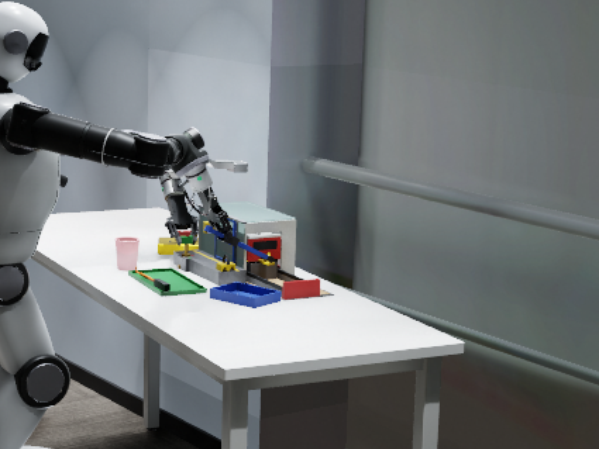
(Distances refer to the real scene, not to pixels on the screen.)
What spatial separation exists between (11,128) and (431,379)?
3.651ft

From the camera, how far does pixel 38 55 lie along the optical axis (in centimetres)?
353.4

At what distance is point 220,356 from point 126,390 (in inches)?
82.54

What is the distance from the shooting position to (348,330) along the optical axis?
11.249 feet

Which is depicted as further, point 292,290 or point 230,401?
point 292,290

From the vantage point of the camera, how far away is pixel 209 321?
3462 millimetres

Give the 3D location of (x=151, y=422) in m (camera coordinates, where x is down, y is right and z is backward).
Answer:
(0.669, -0.498, -4.952)

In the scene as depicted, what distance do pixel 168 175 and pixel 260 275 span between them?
0.412 m

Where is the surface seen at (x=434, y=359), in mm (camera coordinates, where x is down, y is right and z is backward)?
(308, 308, -3370)

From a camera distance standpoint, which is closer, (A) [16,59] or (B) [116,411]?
(A) [16,59]

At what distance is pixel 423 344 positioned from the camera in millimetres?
3329

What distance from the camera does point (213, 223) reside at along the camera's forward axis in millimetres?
3768

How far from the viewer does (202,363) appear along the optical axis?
318.1cm

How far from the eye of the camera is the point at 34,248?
3593 millimetres

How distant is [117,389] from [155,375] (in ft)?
1.152

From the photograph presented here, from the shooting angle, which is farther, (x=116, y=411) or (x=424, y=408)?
(x=116, y=411)

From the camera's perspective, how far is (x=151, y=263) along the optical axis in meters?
4.057

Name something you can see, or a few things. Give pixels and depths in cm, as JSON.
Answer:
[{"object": "tray", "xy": [169, 276], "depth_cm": 389.1}]
